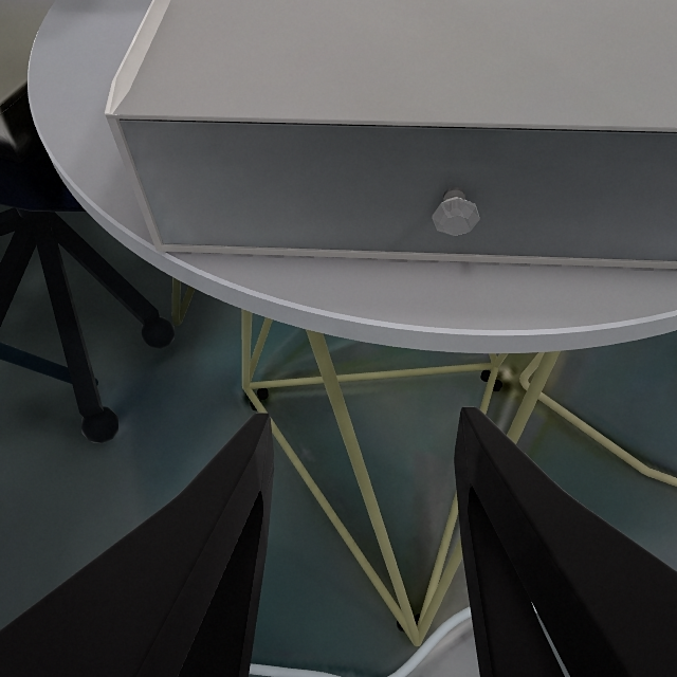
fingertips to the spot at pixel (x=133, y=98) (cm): 15.8
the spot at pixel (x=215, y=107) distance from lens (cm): 20.4
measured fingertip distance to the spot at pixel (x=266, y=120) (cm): 13.0
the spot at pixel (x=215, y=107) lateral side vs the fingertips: left
